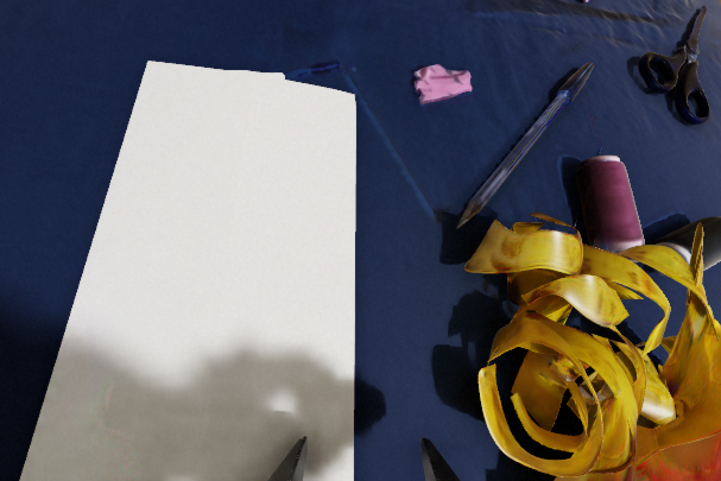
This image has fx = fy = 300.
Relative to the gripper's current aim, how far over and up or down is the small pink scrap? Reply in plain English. 4 centimetres right and 15 centimetres up to line up with the small pink scrap.
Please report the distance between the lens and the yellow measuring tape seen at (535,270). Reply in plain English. Roughly 14 centimetres.
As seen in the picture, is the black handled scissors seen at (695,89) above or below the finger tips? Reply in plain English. The black handled scissors seen at (695,89) appears above the finger tips in the picture.
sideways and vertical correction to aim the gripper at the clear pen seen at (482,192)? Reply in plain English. 6 centimetres right and 9 centimetres up should do it.
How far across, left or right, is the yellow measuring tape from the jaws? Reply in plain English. Around 8 centimetres right.
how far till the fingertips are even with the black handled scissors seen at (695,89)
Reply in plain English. 12 centimetres forward.
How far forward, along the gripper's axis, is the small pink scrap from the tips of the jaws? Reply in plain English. Roughly 8 centimetres ahead of the tips.
